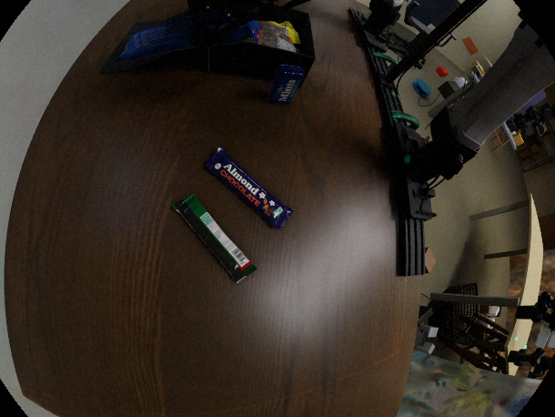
How far away does the blue rectangular container located at (288, 73) sit from the point where this was shot? Measure in centimetres. Answer in JSON. Answer: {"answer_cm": 28.5}
From the camera, how far is the blue long snack packet located at (158, 37)? Measure in centimetres. Answer in JSON. Answer: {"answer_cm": 16.4}
Find the real distance, not the image one, between the blue long snack packet located at (158, 37) and the dark blue chocolate bar located at (251, 188). Measure in centimetres. Answer in JSON. Answer: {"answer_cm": 22.6}
Let me know the depth of the dark blue chocolate bar located at (251, 188). Measure in centimetres. Answer in JSON. Answer: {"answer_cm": 29.7}
Would you say pixel (166, 400) lies more than 8.9 cm from where the camera is? Answer in JSON. Answer: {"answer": true}
which one closer to camera, pixel (182, 240) or pixel (310, 15)? Answer in JSON. Answer: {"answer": "pixel (182, 240)"}
Range to pixel (54, 110)? Measure in centimetres. Answer in JSON. Answer: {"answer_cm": 24.2}
